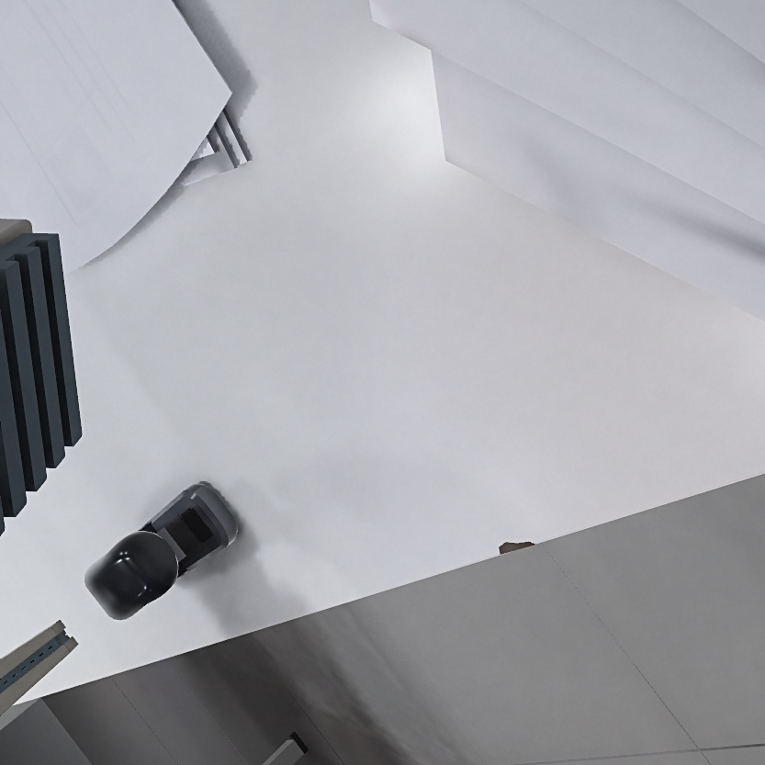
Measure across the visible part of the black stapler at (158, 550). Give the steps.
Physical span ≈ 2.9 cm
Edge pixels: (141, 527), (179, 577)
Apparent span = √((179 - 141)² + (577 - 527)²) = 63 px
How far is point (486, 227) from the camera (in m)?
0.283
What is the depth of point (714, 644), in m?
1.454
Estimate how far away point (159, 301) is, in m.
0.422
